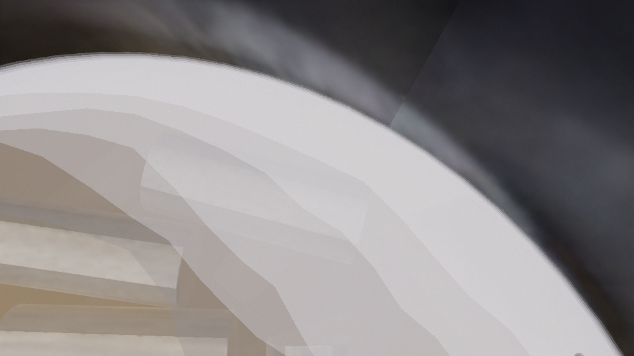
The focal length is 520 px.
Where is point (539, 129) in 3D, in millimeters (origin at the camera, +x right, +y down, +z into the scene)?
(28, -6, 65)

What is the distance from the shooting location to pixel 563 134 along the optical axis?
6.2 centimetres

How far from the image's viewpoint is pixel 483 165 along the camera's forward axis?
85 mm

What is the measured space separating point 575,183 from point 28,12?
8.6cm

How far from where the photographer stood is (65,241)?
0.098 meters

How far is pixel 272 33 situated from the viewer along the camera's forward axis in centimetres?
8.0

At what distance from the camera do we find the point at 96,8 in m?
0.083

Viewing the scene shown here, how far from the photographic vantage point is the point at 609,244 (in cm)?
7.4

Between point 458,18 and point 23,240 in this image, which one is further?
point 23,240

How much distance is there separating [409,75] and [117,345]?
0.070 m

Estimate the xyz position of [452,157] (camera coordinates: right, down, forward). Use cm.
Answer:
(2.4, -0.4, 9.1)

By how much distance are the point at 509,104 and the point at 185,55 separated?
61mm

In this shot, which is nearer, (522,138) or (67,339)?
(522,138)

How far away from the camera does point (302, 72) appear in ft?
0.299

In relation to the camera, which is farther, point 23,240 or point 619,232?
point 23,240

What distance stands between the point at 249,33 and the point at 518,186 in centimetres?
4.9

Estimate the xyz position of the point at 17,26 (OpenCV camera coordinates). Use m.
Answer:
(-0.050, -0.025, 0.087)

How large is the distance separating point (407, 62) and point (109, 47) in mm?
57

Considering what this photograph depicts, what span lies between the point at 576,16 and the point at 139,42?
0.242ft

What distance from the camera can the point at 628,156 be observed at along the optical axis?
57mm

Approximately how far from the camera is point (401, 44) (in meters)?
0.067
